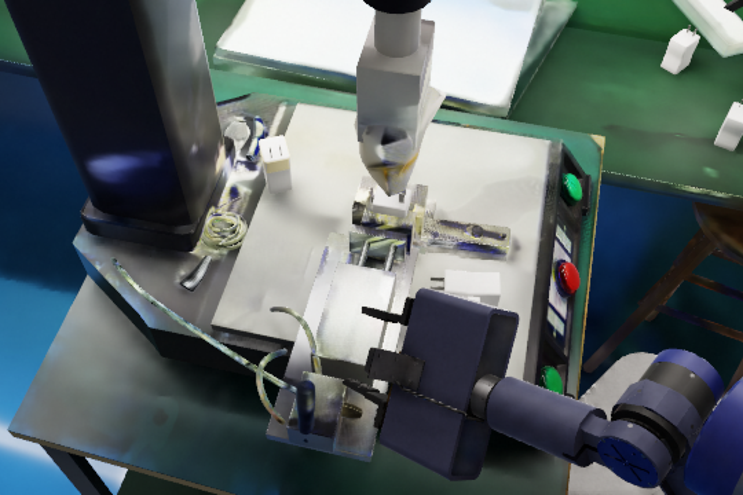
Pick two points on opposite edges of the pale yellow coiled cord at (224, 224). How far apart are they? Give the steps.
Real span ≈ 5.6 cm
Endpoints: (203, 229), (246, 221)
Apparent span = √((246 - 203)² + (229 - 221)²) = 44 px
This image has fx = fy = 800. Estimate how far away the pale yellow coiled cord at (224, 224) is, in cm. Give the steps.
Distance from the camera = focal length · real span / apparent span = 800 · 5.6 / 44 = 101.8 cm
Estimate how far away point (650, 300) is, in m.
1.64
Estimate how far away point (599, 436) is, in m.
0.58
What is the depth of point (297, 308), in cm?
94.2
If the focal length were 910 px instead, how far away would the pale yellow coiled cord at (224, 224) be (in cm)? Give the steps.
Distance from the camera = focal length · real span / apparent span = 910 · 5.6 / 44 = 115.8 cm
